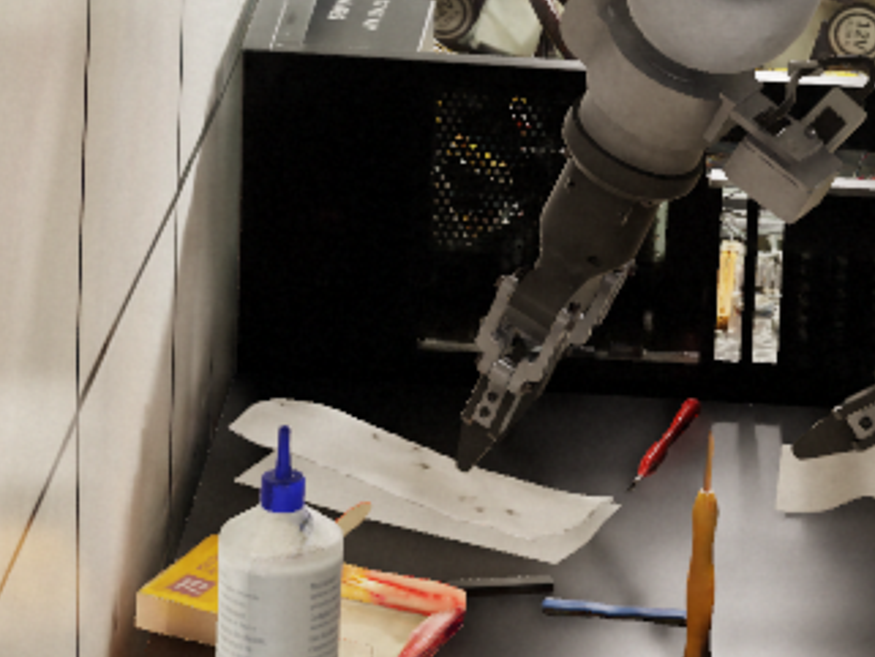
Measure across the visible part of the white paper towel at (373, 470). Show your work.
True size ≈ 19.7 cm
Endpoints: (232, 429), (592, 534)
Apparent size = √((592 - 232)² + (534 - 429)²) = 375 px
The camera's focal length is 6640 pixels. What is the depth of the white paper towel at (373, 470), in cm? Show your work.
Distance from the camera = focal length × true size / apparent size = 6640 × 19.7 / 375 = 348.8 cm
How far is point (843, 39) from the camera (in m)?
3.905
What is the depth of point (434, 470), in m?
3.481
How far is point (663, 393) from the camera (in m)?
3.638
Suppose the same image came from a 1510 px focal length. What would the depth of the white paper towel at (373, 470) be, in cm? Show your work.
Distance from the camera = focal length × true size / apparent size = 1510 × 19.7 / 375 = 79.3 cm
